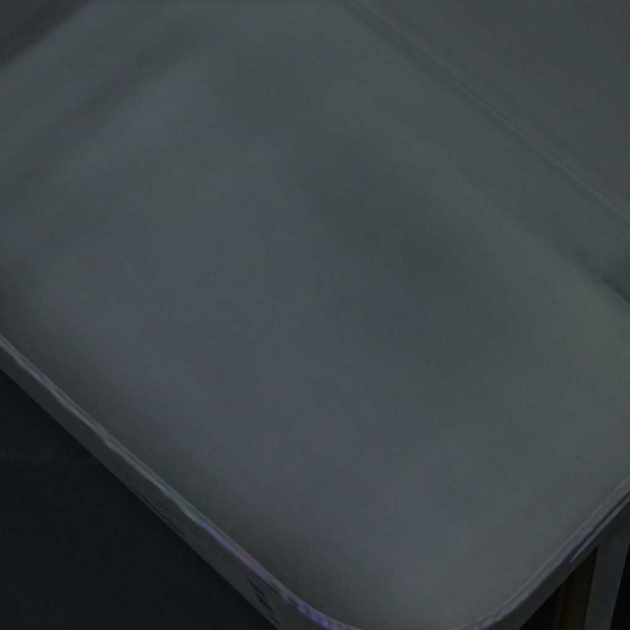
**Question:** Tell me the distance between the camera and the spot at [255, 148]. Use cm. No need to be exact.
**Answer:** 58

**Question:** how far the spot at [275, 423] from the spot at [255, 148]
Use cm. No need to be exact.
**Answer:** 10

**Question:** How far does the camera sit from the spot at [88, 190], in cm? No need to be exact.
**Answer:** 58

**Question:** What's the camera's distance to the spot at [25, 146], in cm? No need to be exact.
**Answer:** 58

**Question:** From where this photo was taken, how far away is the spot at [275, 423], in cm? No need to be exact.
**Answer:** 54

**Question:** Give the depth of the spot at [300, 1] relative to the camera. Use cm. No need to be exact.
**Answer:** 61

